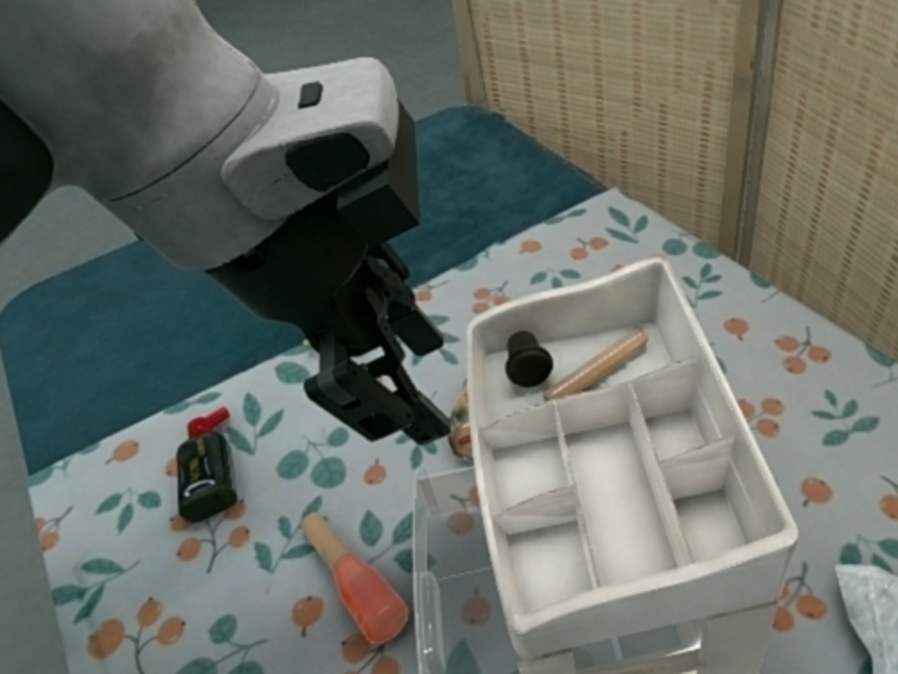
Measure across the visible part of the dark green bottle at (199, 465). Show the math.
True size ~ 4.8 cm
Edges: (176, 466), (233, 464)
Apparent size = sqrt((233 - 176)**2 + (466 - 464)**2) = 57 px
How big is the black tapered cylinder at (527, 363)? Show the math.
True size ~ 3.7 cm
Edges: (506, 342), (545, 381)
Apparent size = sqrt((545 - 506)**2 + (381 - 342)**2) = 55 px
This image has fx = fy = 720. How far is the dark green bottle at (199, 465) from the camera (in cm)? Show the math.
Depth = focal length * true size / apparent size = 720 * 4.8 / 57 = 60.6 cm
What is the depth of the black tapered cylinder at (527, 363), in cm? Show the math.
Depth = focal length * true size / apparent size = 720 * 3.7 / 55 = 48.4 cm
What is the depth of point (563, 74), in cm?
107.1
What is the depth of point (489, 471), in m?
0.413
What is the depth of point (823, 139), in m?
0.864
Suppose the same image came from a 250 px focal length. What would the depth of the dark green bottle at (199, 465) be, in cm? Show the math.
Depth = focal length * true size / apparent size = 250 * 4.8 / 57 = 21.1 cm
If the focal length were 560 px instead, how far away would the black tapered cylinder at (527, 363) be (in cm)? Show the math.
Depth = focal length * true size / apparent size = 560 * 3.7 / 55 = 37.7 cm
